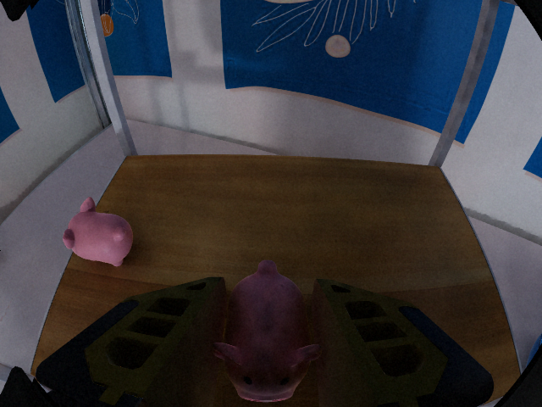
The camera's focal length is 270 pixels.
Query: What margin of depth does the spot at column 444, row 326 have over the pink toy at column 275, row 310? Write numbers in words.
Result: three centimetres
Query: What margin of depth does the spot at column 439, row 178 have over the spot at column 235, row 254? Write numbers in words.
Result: five centimetres
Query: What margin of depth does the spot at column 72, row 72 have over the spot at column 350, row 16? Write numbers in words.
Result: twenty centimetres
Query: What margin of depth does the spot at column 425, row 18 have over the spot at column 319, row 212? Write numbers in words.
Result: eight centimetres
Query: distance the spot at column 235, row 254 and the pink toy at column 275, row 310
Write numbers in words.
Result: seven centimetres
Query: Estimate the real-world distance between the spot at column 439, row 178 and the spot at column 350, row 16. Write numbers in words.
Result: twenty-six centimetres
